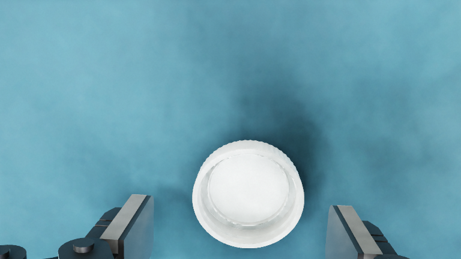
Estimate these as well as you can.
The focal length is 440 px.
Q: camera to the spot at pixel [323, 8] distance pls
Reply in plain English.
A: I'd say 0.145 metres.
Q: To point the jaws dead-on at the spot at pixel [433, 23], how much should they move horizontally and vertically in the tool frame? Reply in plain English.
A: Aligning the claw with the spot at pixel [433, 23] in the gripper's frame takes 0.063 metres right and 0.069 metres up.
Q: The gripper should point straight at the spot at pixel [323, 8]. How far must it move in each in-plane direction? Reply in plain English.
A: The move is 0.027 metres right and 0.074 metres up.
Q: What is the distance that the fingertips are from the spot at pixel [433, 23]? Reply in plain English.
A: The fingertips are 0.094 metres from the spot at pixel [433, 23].
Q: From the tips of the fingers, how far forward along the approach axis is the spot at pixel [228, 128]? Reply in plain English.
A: 0.015 metres forward.
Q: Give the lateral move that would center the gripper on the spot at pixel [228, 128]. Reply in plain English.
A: Estimate: 0.004 metres left.
